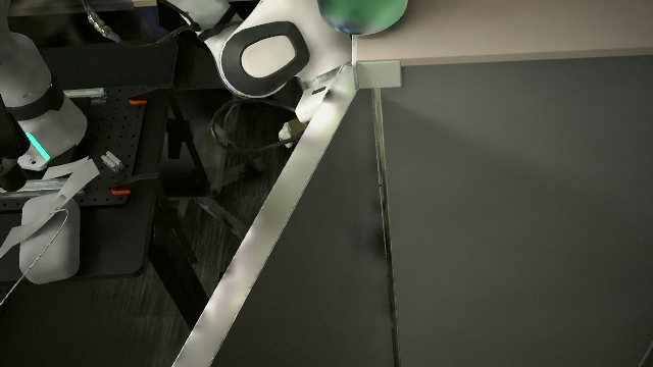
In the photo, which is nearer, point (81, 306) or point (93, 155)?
point (93, 155)

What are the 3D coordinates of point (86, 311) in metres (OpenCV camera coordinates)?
(-0.831, 0.443, 2.656)

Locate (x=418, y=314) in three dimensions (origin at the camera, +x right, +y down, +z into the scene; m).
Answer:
(0.139, 0.198, 1.159)

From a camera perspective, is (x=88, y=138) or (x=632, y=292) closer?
(x=632, y=292)

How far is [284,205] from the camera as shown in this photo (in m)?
0.677

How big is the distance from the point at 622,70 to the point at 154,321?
7.065 feet

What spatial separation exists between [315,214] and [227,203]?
2157mm

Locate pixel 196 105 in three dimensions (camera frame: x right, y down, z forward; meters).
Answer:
(-0.419, -0.251, 2.471)

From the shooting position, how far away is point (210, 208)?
274.5 centimetres

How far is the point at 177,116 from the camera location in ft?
5.350

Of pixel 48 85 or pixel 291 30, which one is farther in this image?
pixel 48 85

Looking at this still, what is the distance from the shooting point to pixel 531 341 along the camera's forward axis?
4.011 ft

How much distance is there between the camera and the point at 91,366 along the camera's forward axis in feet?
8.317

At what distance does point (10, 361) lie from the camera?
8.456 ft

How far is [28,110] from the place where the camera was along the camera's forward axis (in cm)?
137.4

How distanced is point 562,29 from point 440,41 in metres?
0.113

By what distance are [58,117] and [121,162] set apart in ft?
0.464

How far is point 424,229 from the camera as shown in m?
0.961

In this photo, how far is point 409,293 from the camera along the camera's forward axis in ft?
3.619

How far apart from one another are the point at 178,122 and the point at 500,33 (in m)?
1.047

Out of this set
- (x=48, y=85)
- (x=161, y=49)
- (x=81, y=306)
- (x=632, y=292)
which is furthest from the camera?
(x=81, y=306)

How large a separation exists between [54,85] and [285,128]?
54.8cm

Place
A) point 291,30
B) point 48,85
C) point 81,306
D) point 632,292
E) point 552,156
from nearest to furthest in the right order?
point 552,156
point 291,30
point 632,292
point 48,85
point 81,306
